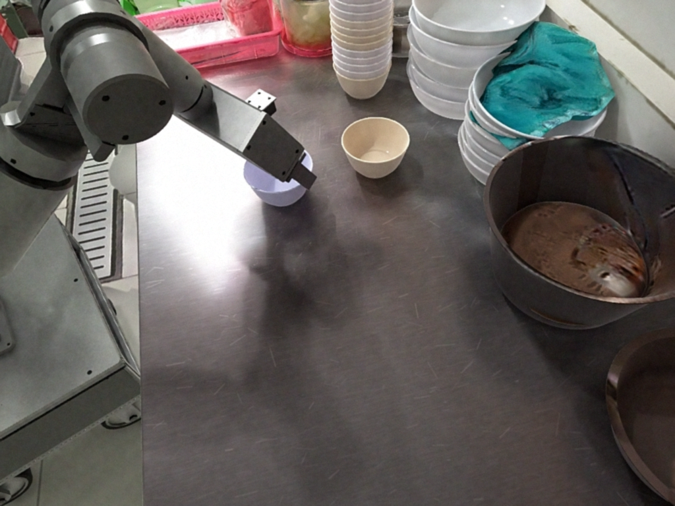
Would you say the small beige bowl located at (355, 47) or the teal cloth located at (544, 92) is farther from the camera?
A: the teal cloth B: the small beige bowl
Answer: B
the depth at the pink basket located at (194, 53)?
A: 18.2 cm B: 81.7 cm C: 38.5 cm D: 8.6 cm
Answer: B
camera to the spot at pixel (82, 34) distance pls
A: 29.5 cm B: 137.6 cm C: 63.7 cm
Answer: A
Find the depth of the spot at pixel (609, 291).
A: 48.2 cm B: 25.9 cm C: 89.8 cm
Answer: A
